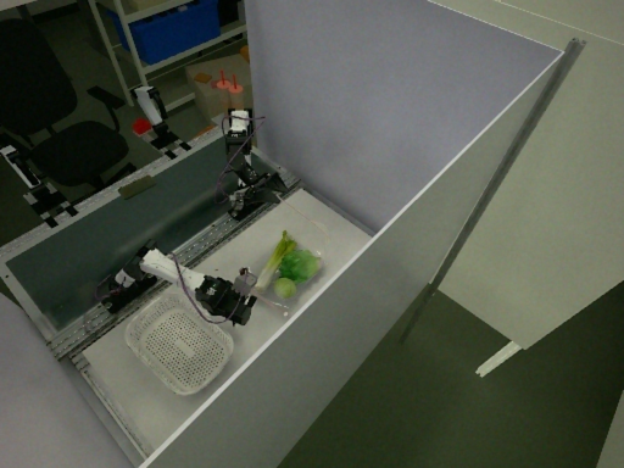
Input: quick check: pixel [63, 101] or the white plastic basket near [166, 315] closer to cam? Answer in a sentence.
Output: The white plastic basket near [166, 315] is in front.
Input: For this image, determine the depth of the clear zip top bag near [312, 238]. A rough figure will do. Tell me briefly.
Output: About 1.5 metres from the camera.
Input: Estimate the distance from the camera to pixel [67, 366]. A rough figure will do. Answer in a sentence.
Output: I'd say 1.3 metres.
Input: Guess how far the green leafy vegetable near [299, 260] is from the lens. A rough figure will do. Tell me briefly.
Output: Looks like 1.4 metres.
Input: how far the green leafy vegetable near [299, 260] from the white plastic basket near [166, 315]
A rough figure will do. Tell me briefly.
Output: ~0.5 metres
